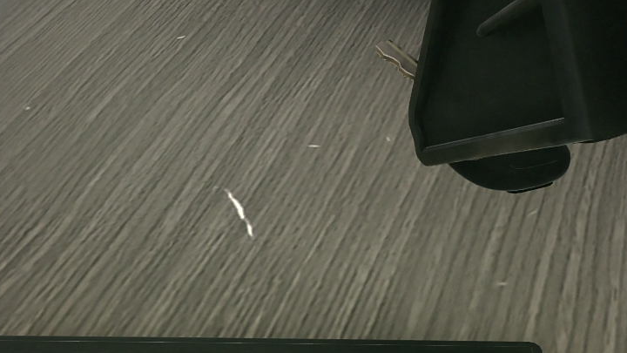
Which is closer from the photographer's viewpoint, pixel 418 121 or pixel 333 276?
pixel 418 121

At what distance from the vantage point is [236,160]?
371mm

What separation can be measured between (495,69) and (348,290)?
118 mm

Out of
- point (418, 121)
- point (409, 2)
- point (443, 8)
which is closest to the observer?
point (443, 8)

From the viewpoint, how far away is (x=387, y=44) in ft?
0.939

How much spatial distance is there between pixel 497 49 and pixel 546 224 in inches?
5.52

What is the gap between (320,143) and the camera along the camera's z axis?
0.379 meters

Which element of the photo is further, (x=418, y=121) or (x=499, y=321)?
(x=499, y=321)

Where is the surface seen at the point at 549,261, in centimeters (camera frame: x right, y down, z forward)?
(6.6, 2.4, 33.0)

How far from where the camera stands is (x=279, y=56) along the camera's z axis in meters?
0.427

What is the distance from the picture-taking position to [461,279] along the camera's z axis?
1.062ft

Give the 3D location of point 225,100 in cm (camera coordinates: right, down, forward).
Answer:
(-3.0, -2.6, 40.1)

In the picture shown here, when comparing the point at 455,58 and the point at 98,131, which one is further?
the point at 98,131

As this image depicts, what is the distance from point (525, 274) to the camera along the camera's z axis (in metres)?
0.326

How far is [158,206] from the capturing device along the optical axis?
1.151 feet

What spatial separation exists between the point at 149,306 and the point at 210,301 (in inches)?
0.64

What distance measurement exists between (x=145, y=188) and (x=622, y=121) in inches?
8.34

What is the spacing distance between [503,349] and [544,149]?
0.168ft

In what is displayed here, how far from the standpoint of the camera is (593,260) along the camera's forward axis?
331mm

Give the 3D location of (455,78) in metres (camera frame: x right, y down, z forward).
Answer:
(0.027, -0.019, 0.229)

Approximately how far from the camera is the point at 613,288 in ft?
1.054

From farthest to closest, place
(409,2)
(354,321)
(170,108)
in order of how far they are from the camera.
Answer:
(409,2) > (170,108) > (354,321)
